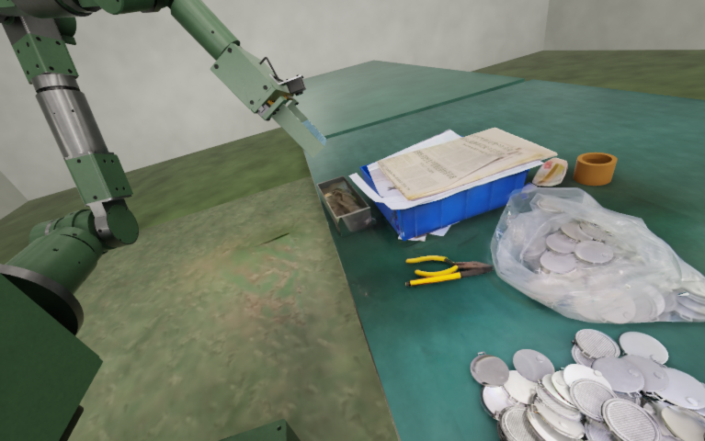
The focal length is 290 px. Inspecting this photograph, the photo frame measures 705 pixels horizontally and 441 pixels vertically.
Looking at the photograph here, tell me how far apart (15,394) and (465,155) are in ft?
2.48

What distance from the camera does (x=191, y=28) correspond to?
39.2 centimetres

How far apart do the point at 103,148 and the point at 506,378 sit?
2.449 feet

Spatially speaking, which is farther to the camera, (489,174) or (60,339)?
(489,174)

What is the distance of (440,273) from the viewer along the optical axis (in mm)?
485

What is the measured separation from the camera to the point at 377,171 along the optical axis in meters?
0.67

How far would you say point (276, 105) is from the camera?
38.1cm

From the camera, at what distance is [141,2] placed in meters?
0.35

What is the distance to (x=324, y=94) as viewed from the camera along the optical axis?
219.1 centimetres

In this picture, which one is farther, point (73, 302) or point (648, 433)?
point (73, 302)

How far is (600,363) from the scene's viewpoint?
325mm

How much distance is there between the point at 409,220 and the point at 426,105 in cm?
100.2

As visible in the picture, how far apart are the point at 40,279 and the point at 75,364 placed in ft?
0.40

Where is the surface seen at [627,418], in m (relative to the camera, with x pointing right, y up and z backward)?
(0.255, -0.183, -0.271)

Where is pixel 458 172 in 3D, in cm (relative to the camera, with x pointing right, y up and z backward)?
(20.8, 9.6, -57.5)

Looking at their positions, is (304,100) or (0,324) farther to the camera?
(304,100)

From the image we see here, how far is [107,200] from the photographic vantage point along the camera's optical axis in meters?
0.54
